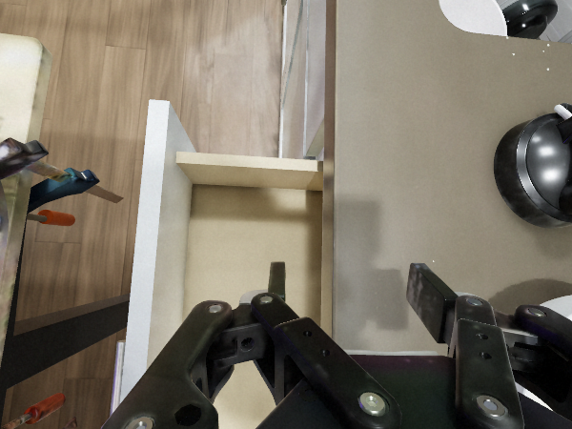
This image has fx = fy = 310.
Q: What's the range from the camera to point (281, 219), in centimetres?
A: Around 41.6 cm.
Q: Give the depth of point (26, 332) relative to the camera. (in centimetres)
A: Somewhere near 41.3 cm.
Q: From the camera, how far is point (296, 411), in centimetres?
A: 7.2 cm from the camera.
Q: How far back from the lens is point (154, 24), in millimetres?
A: Somewhere near 1252 mm.
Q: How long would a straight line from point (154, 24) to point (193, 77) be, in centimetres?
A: My estimate is 26.9 cm.
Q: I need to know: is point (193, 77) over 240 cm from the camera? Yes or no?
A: No
